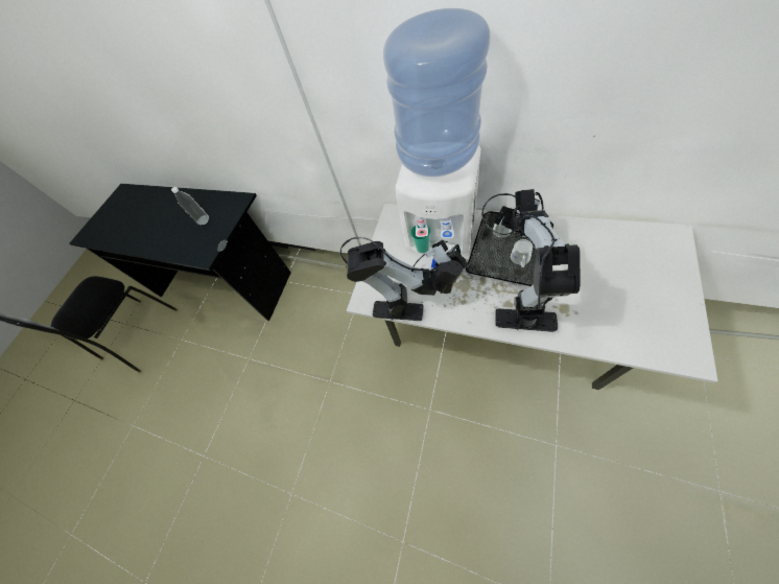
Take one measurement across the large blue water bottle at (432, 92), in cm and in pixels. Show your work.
Actual size ≈ 24.7 cm
Endpoints: (389, 92), (481, 92)
Apparent size = 481 - 389 = 92 px
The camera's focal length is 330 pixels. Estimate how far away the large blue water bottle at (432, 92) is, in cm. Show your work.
Depth = focal length · actual size / apparent size = 330 · 24.7 / 92 = 88.6 cm
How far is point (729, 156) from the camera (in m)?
1.017
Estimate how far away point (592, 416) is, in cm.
162.0
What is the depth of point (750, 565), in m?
1.268
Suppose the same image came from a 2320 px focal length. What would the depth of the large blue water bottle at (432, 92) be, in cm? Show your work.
Depth = focal length · actual size / apparent size = 2320 · 24.7 / 92 = 622.9 cm
